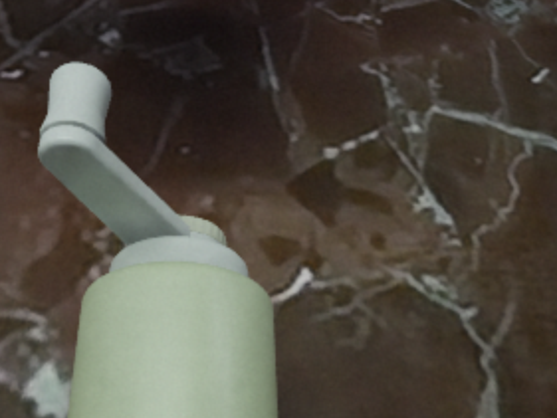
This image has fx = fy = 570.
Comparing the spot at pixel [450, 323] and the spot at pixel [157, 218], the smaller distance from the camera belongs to the spot at pixel [157, 218].
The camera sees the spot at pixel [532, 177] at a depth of 0.258 m.
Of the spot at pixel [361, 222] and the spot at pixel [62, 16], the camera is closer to the spot at pixel [361, 222].
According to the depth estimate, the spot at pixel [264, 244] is 0.224 m from the camera.
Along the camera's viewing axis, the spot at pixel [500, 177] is 0.256 m out.
